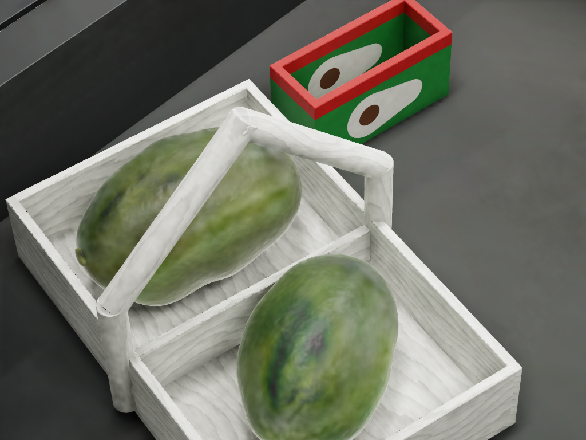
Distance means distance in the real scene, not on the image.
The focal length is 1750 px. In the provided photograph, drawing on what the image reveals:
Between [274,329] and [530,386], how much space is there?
0.366 feet

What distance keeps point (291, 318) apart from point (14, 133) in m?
0.157

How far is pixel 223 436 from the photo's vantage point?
0.659 meters

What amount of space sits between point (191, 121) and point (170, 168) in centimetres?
6.3

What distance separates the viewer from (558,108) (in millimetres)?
771

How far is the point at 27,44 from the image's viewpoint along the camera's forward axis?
70.3 centimetres

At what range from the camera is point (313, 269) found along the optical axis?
64.3 cm

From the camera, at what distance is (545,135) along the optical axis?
76.0 cm

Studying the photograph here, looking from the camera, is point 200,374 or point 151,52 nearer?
point 200,374

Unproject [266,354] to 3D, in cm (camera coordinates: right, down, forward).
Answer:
(-0.9, 4.8, 62.6)

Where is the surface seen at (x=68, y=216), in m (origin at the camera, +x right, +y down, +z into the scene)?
(-0.092, -0.001, 0.719)

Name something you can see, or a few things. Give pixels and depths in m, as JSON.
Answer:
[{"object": "green fruit", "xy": [335, 344], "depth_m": 0.623}]

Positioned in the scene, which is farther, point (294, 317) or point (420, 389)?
point (420, 389)

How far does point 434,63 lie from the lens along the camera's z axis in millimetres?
754

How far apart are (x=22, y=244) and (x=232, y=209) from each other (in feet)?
0.318

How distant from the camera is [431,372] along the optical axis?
67.5cm

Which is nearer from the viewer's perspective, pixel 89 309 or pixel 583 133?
pixel 89 309

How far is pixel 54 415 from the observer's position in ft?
2.204
